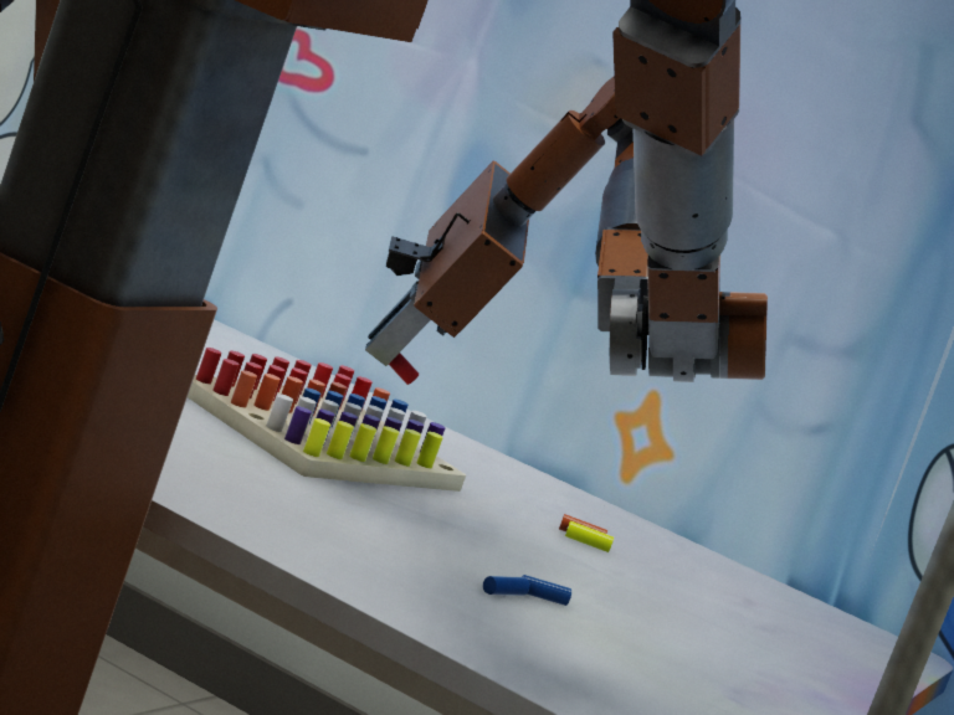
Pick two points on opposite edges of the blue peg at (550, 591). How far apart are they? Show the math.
Physical size ≈ 3.5 cm
Edge pixels: (529, 585), (571, 597)
Apparent size = √((571 - 529)² + (597 - 585)²) = 44 px
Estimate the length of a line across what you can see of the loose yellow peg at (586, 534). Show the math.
Physical size ≈ 4.0 cm
Edge pixels: (567, 528), (611, 544)
Apparent size = √((611 - 567)² + (544 - 528)²) = 47 px
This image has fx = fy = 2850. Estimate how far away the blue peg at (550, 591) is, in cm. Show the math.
Distance = focal length × physical size / apparent size = 2850 × 3.5 / 44 = 226.7 cm
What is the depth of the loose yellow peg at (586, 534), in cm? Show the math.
Distance = focal length × physical size / apparent size = 2850 × 4.0 / 47 = 242.6 cm
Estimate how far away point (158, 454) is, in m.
2.033
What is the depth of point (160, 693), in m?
3.908
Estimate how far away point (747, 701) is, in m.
2.162
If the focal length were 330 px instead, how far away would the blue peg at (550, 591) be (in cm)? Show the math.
Distance = focal length × physical size / apparent size = 330 × 3.5 / 44 = 26.2 cm
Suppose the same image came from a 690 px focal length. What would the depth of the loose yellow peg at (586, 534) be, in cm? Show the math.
Distance = focal length × physical size / apparent size = 690 × 4.0 / 47 = 58.7 cm
